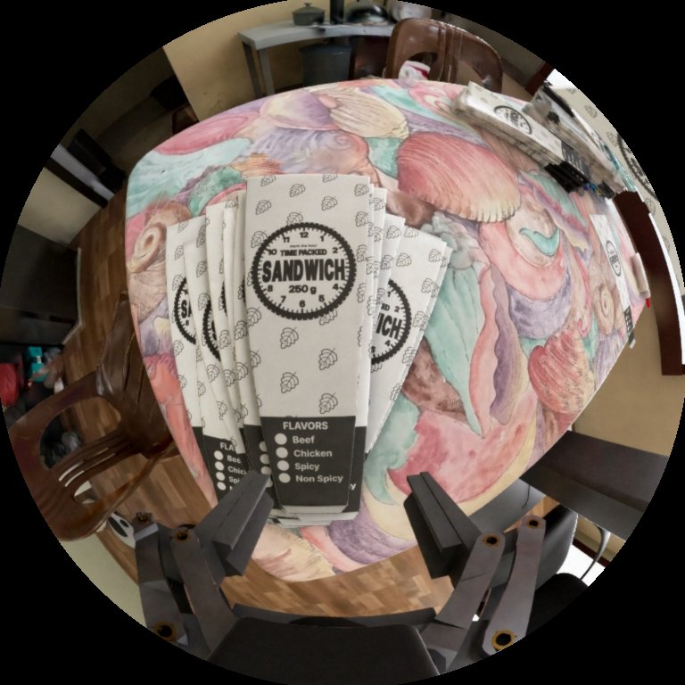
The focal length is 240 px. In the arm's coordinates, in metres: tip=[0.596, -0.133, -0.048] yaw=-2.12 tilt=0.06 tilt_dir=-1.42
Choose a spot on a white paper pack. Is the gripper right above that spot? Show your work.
White paper pack: at (326, 280)
Going straight down, the gripper lands at: (336, 453)
Error right in the picture ≈ -0.007 m
Error up in the picture ≈ 0.130 m
Picture right, in the arm's axes = (cos(yaw), sin(yaw)) = (cos(-2.12), sin(-2.12)) = (-0.522, -0.853)
Picture up, in the arm's axes = (-sin(yaw), cos(yaw)) = (0.853, -0.522)
Move = error right × picture right + error up × picture up = -0.007 × (-0.522, -0.853) + 0.130 × (0.853, -0.522) = (0.115, -0.062) m
Goal = tip + move = (0.596, -0.133) + (0.115, -0.062) = (0.711, -0.195) m
Distance to move = √(0.115² + (-0.062)²) = 0.131 m
Lined up (within 0.02 m)? 0.131 ≥ 0.02, so no
